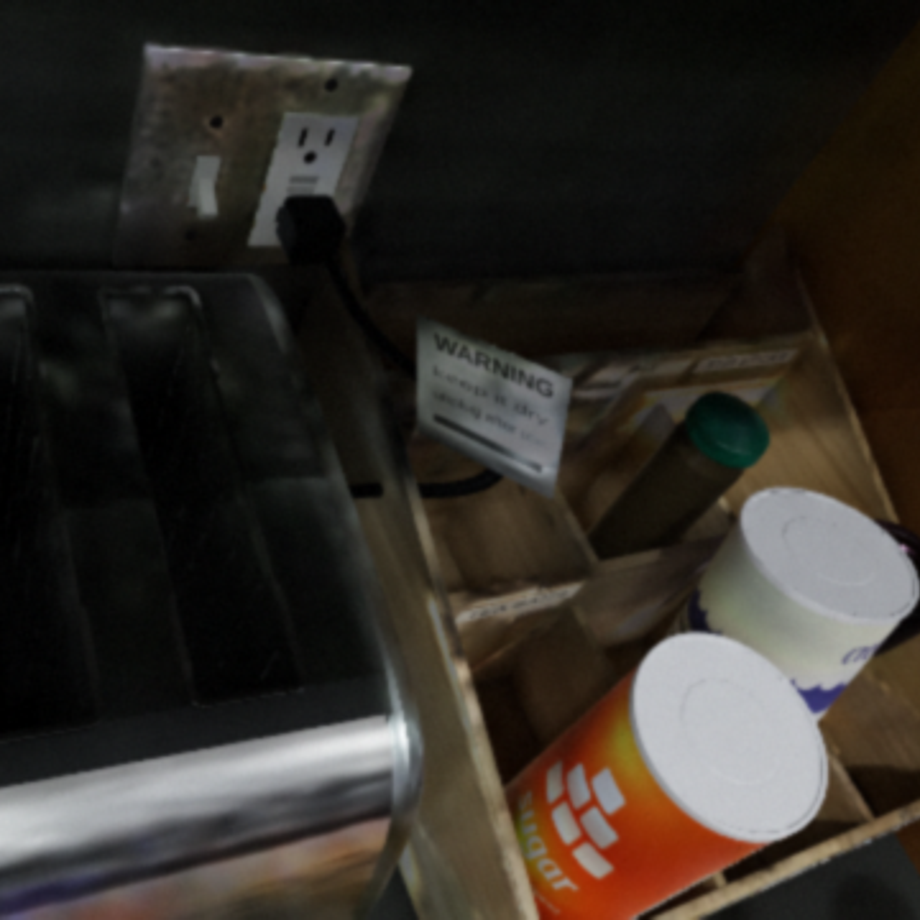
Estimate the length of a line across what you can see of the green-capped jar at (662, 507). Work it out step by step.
True size ≈ 3.7 cm
Endpoints: (630, 480), (689, 529)
Size in pixels = √((689 - 630)² + (529 - 480)²) = 77 px
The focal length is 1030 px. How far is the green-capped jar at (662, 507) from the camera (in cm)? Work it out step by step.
Depth = focal length · true size / size in pixels = 1030 · 3.7 / 77 = 49.5 cm
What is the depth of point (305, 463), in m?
0.35
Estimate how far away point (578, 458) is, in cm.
59.7
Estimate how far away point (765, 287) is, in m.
0.62
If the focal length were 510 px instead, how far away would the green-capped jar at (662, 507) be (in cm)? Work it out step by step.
Depth = focal length · true size / size in pixels = 510 · 3.7 / 77 = 24.5 cm
